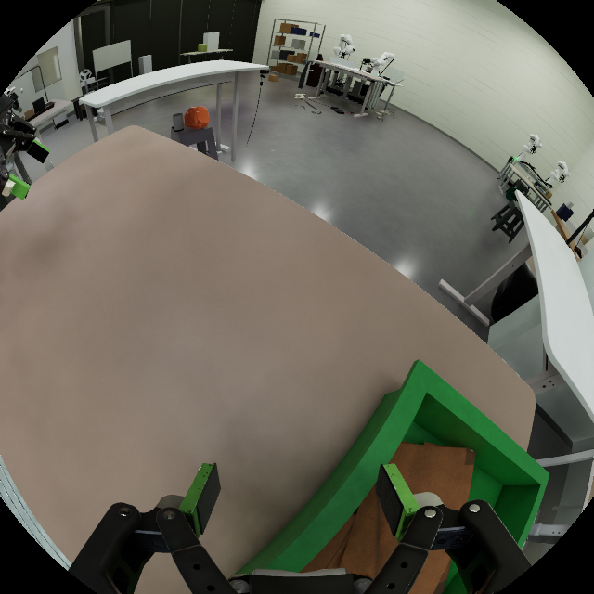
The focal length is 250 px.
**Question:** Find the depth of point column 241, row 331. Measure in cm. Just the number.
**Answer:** 26.0

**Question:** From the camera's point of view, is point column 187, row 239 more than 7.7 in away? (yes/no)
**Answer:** yes

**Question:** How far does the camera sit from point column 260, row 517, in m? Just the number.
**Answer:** 0.165

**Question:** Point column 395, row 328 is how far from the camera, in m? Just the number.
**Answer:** 0.297

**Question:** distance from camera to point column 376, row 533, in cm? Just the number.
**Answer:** 15.0

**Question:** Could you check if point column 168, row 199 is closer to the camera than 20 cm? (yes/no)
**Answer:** no

